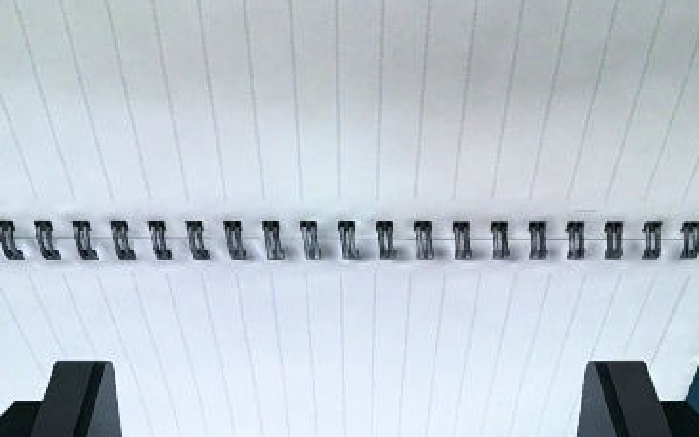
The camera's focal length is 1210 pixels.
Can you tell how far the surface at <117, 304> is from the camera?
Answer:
The surface at <117, 304> sits about 0.290 m away.
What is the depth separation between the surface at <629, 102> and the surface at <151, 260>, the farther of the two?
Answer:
Something like 0.046 m.
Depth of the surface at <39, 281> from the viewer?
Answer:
That's 0.281 m.
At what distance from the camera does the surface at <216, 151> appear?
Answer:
0.241 m from the camera.
